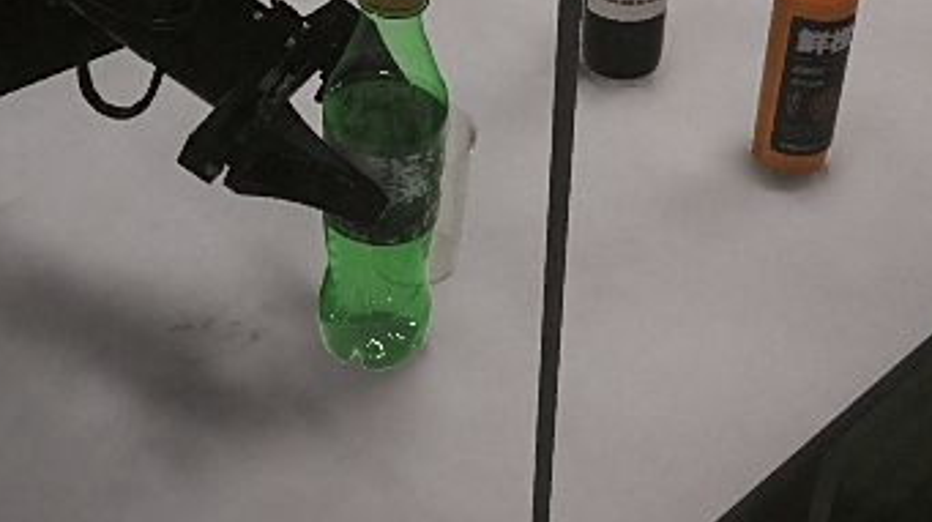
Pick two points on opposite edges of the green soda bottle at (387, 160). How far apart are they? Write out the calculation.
Actual size ≈ 5.1 cm
Edges: (344, 160), (445, 162)
Size in pixels = sqrt((445 - 344)^2 + (162 - 160)^2) = 101 px
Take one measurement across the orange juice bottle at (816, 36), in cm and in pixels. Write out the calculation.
Actual size ≈ 5.2 cm
Edges: (768, 29), (849, 41)
Size in pixels = sqrt((849 - 768)^2 + (41 - 29)^2) = 82 px
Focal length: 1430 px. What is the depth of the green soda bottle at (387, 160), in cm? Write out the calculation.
Depth = focal length * actual size / size in pixels = 1430 * 5.1 / 101 = 72.2 cm
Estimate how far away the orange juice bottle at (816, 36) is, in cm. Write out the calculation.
Depth = focal length * actual size / size in pixels = 1430 * 5.2 / 82 = 90.7 cm
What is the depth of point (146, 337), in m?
0.802
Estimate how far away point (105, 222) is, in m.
0.878
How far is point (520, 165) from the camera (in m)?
0.951
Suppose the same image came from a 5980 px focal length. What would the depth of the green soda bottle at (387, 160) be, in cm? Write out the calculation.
Depth = focal length * actual size / size in pixels = 5980 * 5.1 / 101 = 302.0 cm
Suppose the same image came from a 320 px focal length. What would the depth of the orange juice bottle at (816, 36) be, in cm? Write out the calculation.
Depth = focal length * actual size / size in pixels = 320 * 5.2 / 82 = 20.3 cm
